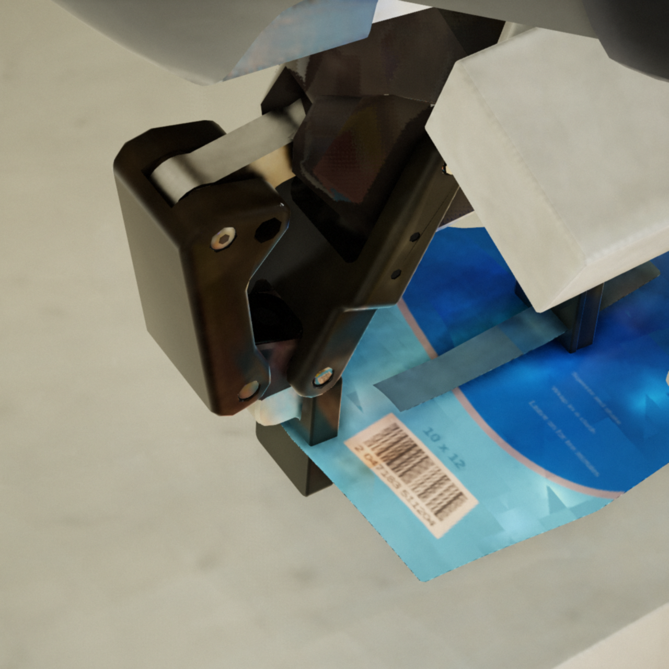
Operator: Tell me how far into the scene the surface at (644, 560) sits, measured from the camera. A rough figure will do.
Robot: 0.61 metres
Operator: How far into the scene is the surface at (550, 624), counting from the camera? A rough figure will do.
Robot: 0.59 metres
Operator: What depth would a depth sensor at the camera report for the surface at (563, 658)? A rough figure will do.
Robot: 0.59 metres
